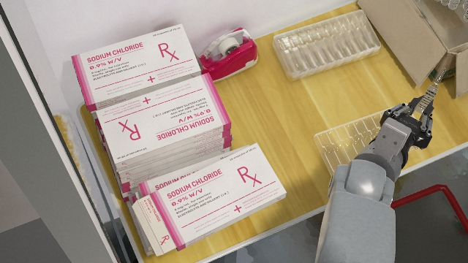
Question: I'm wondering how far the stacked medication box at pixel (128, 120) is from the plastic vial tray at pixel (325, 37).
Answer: ~0.5 meters

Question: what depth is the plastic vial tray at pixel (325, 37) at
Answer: ~1.5 meters

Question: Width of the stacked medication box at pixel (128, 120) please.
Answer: ~0.1 meters

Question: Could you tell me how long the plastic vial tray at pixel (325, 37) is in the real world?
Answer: ~0.2 meters

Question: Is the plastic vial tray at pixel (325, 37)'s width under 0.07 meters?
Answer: no

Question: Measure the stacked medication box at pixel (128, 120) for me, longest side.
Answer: ~0.2 meters

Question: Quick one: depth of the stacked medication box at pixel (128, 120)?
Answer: ~1.2 meters

